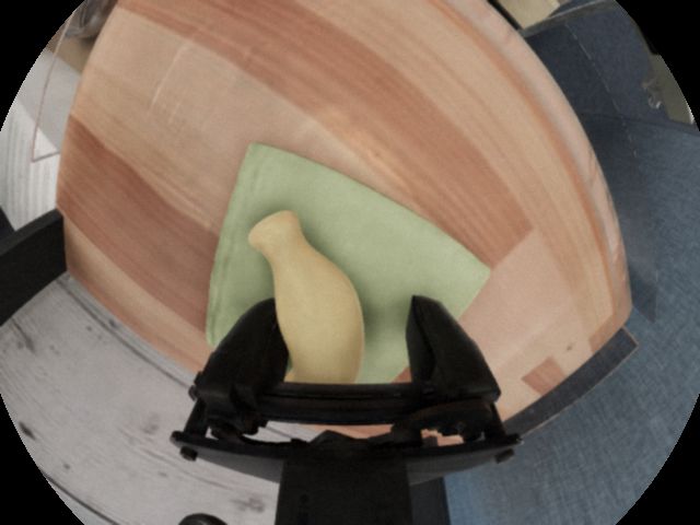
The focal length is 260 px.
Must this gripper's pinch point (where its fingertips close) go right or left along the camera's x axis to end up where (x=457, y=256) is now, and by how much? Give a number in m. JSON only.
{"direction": "right", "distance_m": 0.043}

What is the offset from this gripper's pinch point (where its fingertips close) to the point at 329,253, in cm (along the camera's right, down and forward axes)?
(-0.6, -2.6, -1.5)

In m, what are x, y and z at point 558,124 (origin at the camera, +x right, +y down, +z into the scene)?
(0.085, -0.057, 0.070)

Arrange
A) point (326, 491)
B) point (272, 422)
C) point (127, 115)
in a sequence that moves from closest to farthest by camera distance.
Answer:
point (326, 491)
point (127, 115)
point (272, 422)

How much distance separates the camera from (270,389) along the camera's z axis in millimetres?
70

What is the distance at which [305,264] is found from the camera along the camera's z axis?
0.074 metres

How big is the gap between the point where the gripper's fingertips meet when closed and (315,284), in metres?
0.039

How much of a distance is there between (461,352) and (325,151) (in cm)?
7.8

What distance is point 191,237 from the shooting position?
96 millimetres

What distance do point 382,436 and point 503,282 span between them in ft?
0.293

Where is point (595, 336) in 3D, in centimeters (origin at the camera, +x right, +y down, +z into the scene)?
(19.6, 5.9, 13.2)

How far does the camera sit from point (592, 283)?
108 mm

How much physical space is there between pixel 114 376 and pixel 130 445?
4.4 centimetres

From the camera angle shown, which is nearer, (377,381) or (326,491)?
(326,491)

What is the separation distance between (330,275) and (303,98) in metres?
0.059

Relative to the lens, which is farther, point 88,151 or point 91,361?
point 91,361

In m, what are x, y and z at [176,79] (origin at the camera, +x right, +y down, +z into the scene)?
(-0.065, -0.069, 0.064)

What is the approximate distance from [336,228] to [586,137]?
12.0 centimetres

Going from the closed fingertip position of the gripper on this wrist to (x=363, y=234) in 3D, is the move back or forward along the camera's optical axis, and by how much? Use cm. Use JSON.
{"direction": "back", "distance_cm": 1.9}

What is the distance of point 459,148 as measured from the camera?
7.9 centimetres

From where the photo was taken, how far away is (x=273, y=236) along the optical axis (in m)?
0.068

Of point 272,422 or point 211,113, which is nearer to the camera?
point 211,113

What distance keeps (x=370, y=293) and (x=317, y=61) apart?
0.087 m

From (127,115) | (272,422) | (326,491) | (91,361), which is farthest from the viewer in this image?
(272,422)

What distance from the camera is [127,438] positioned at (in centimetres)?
8.1

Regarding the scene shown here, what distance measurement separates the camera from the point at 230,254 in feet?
0.306

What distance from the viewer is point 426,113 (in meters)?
0.074
